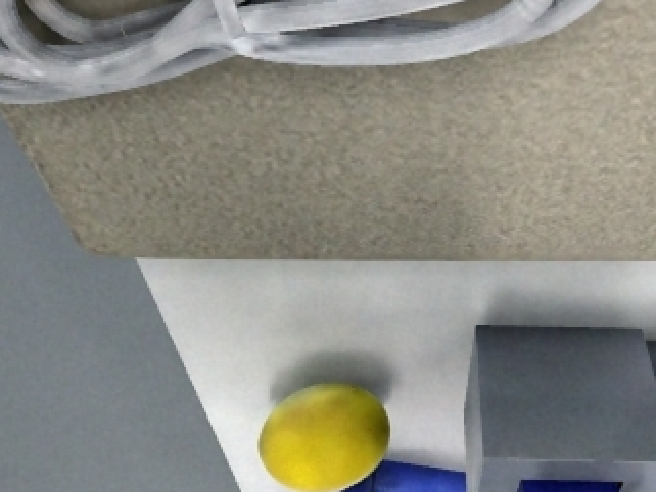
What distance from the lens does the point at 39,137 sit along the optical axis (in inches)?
10.30

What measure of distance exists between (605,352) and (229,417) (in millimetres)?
243

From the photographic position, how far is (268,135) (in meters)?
0.250

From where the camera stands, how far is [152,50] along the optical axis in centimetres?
20.4

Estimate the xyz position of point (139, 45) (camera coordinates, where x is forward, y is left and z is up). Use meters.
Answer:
(0.206, 0.051, 0.055)

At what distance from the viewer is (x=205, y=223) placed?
28.4 centimetres

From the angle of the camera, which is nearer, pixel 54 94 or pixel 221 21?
pixel 221 21

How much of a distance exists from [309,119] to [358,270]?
0.126 meters

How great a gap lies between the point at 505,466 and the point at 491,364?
5.4 cm

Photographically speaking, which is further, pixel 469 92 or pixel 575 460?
pixel 575 460

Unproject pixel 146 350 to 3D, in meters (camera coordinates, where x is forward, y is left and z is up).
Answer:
(1.763, 0.434, -0.254)

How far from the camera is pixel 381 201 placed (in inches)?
10.50

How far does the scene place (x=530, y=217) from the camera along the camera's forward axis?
26.5 cm

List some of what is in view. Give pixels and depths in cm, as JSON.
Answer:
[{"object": "yellow lemon", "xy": [323, 421], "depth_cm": 38.7}, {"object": "grey box", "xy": [540, 429], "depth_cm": 32.9}]

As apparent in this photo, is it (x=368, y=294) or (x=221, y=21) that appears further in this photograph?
(x=368, y=294)

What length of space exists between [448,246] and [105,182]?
0.132 meters

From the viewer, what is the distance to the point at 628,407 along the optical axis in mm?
333

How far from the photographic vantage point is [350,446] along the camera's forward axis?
38.2cm
